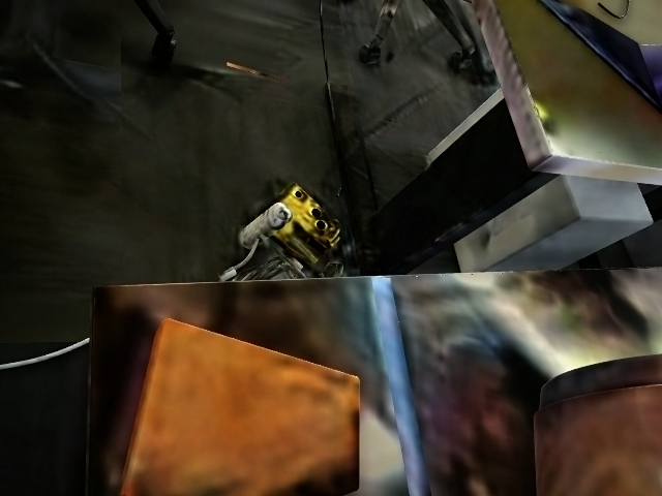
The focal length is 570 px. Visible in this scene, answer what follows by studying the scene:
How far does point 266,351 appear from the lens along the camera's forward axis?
46.9 cm

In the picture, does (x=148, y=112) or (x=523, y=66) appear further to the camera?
(x=148, y=112)

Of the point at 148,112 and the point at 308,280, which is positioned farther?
the point at 148,112

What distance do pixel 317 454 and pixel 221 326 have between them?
0.442 ft

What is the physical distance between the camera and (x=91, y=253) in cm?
105.0

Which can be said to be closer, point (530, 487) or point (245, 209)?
point (530, 487)

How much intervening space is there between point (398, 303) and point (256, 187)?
0.75m

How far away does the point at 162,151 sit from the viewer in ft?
3.96

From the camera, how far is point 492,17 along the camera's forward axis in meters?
0.62

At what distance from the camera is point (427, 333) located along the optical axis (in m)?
0.60

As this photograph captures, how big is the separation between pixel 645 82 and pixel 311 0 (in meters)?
1.16

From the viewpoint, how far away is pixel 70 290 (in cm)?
100.6

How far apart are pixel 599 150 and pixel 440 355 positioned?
0.27 m

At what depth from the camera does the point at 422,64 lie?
5.761ft

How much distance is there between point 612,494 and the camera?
42.6 cm

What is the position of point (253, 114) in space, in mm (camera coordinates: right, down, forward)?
(-185, -322, 1366)

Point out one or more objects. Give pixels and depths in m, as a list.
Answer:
- office chair (157, 20): 1.227 m

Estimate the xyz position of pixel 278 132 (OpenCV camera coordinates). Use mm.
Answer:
(-127, -280, 1377)
